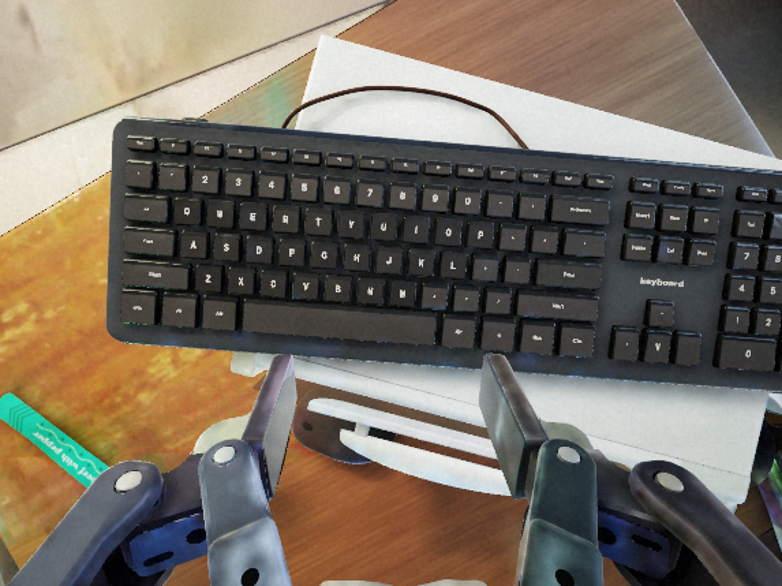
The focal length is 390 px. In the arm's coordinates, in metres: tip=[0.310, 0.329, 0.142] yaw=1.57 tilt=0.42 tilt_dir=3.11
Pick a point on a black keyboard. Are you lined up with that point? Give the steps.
Black keyboard: pixel (601, 301)
Going straight down, the gripper lands at: (378, 327)
Offset right in the picture ~ 0.135 m
Offset up in the picture ~ 0.015 m
Picture right, in the arm's axes = (cos(yaw), sin(yaw)) = (cos(1.57), sin(1.57)) = (0.001, 1.000)
Picture up, in the arm's axes = (-sin(yaw), cos(yaw)) = (-1.000, 0.001)
Move = offset right * picture right + offset up * picture up = 0.135 * (0.001, 1.000) + 0.015 * (-1.000, 0.001) = (-0.015, 0.135) m
Target = tip + move = (0.310, 0.329) + (-0.015, 0.135) = (0.295, 0.464) m
Distance to move = sqrt((-0.015)**2 + 0.135**2) = 0.136 m
Lined up (within 0.02 m)? 0.136 >= 0.02, so no
